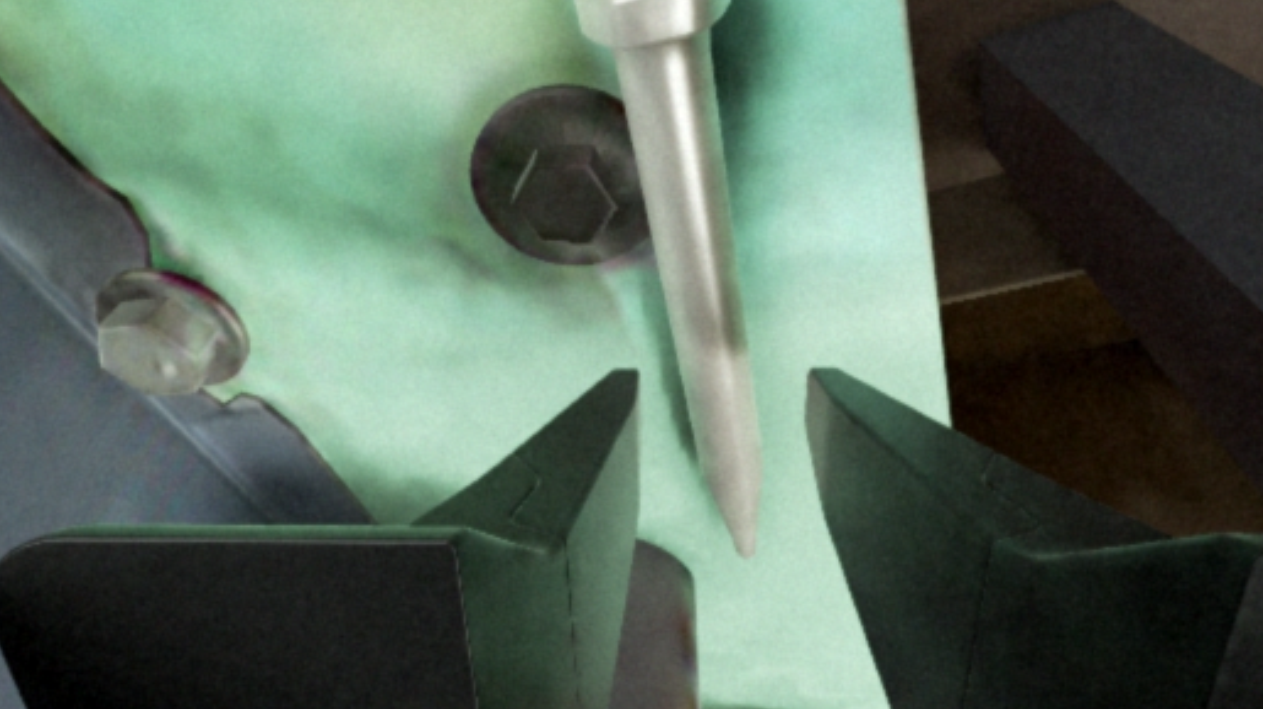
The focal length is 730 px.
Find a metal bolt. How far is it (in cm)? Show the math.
Position in the image: (167, 320)
Opposite edges: (164, 270), (180, 394)
Span in pixels = √((180 - 164)² + (394 - 270)²) = 125 px
Real span ≈ 2.3 cm
Distance from the camera = focal length × real span / span in pixels = 730 × 2.3 / 125 = 13.4 cm
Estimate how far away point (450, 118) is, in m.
0.11
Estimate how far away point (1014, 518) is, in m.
0.06
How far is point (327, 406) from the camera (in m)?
0.15
